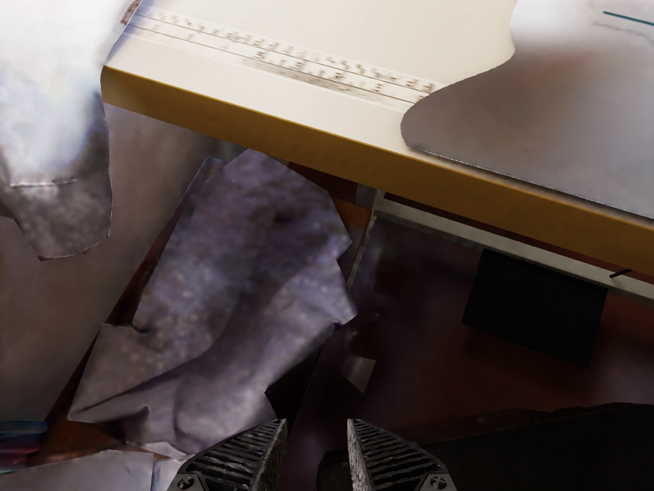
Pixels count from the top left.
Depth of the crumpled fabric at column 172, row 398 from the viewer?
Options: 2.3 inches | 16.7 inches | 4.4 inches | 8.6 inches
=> 16.7 inches
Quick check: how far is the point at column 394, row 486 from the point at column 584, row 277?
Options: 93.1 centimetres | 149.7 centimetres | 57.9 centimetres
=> 93.1 centimetres
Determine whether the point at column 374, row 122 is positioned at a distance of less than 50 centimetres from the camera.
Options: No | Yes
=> Yes
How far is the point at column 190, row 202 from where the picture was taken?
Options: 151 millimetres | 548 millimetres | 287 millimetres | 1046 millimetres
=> 548 millimetres
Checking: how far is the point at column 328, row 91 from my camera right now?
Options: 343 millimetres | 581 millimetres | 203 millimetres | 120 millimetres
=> 203 millimetres
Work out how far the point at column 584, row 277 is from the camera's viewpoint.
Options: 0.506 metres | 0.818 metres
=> 0.818 metres
